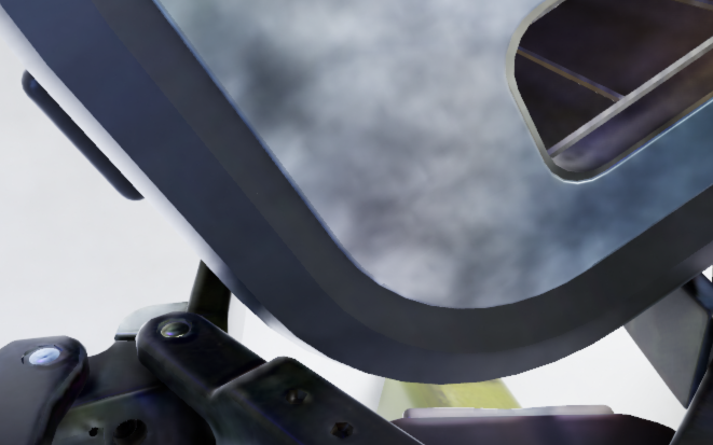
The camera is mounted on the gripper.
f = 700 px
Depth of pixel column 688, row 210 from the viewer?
11.9 cm
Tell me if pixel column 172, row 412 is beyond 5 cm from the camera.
Yes
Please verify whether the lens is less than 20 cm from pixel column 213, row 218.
Yes
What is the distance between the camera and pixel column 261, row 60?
8.5 cm
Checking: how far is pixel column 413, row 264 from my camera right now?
10.6 cm
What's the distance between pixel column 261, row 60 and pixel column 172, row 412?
5.8 cm
